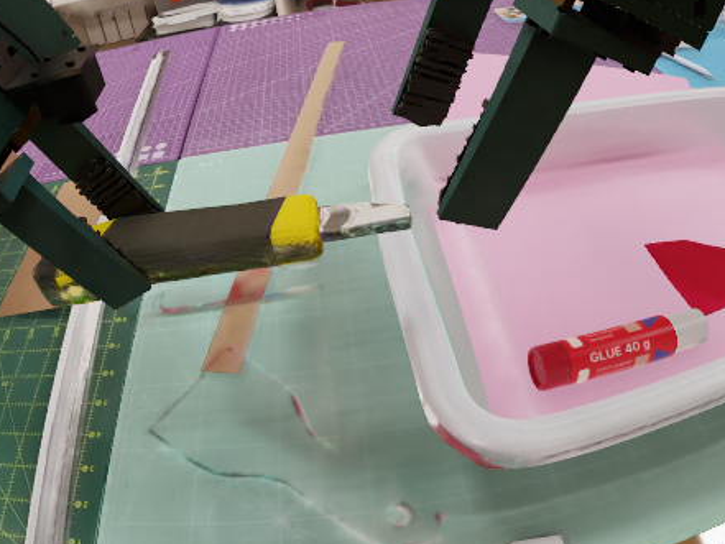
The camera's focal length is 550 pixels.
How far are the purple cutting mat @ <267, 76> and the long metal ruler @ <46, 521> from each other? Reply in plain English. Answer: 58.7 cm
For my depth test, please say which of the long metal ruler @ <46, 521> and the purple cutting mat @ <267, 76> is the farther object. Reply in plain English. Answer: Looks like the purple cutting mat.
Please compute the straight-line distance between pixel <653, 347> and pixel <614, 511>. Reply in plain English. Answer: Looks like 9.6 cm.
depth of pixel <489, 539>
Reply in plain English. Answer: Looks like 26.1 cm.
